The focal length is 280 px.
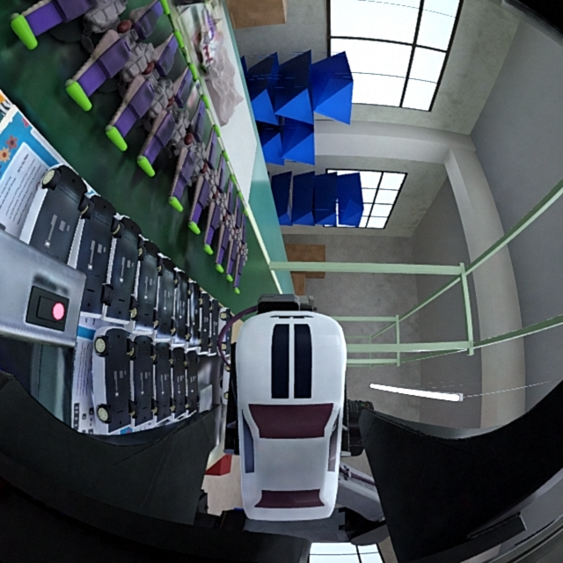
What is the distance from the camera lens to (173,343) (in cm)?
41.8

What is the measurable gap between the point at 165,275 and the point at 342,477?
1.285ft

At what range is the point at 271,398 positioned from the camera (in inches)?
4.84

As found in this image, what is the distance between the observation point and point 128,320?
302 mm

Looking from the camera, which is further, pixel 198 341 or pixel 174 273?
pixel 198 341

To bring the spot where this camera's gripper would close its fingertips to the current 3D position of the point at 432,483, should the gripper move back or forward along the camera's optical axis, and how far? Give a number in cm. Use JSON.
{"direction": "back", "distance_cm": 6.6}

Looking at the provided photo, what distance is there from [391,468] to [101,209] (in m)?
0.322

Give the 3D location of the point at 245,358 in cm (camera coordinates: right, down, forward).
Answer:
(-1.7, 3.6, 12.6)

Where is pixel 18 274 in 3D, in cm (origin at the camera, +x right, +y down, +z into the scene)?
(-9.8, -0.3, 7.1)

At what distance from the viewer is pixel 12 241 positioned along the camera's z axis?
0.220ft

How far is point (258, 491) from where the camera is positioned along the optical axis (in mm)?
111

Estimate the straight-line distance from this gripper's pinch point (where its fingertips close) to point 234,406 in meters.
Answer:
0.112

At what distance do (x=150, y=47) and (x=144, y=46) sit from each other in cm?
1.1

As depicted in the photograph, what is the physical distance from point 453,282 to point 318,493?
185.5cm

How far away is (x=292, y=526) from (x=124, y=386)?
15.40 inches

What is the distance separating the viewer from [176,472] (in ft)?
0.241

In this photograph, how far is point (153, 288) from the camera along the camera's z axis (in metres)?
0.361

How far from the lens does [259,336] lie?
0.417ft

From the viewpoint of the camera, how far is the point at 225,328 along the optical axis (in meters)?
0.319

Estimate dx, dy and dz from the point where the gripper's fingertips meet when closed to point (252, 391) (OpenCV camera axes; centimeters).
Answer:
(-1.7, -0.9, 0.2)

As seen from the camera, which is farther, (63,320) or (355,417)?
(355,417)

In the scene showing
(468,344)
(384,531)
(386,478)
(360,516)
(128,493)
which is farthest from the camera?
(468,344)

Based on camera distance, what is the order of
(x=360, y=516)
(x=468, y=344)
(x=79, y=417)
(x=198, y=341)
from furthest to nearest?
(x=468, y=344), (x=198, y=341), (x=360, y=516), (x=79, y=417)

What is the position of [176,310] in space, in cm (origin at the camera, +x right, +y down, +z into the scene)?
(-17.1, 4.8, 43.0)

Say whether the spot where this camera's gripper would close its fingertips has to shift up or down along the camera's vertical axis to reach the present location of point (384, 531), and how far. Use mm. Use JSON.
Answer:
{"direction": "down", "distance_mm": 349}

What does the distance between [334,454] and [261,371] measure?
2.25 inches

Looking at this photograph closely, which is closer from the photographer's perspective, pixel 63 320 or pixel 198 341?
pixel 63 320
